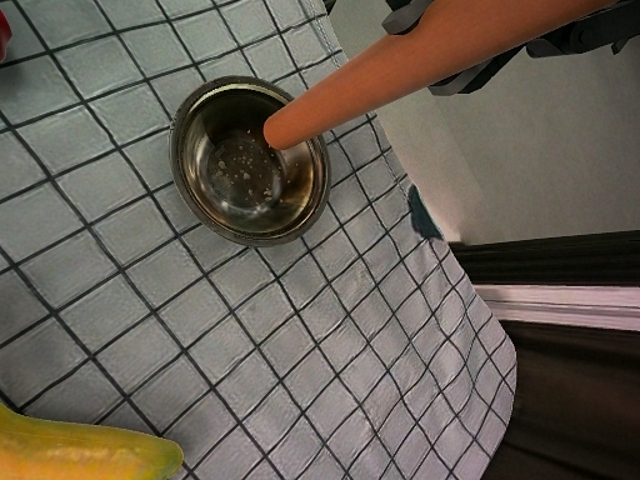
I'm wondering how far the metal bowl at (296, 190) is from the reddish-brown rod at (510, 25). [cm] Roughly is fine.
24 cm
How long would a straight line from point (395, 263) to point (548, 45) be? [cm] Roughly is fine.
28 cm
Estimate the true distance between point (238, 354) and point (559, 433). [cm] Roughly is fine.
38 cm
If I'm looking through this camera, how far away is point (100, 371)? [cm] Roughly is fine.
26 cm
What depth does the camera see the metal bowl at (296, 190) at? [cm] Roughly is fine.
33 cm
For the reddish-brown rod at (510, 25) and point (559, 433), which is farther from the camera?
point (559, 433)
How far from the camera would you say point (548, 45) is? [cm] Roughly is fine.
15 cm
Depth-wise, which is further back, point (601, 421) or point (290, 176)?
point (601, 421)
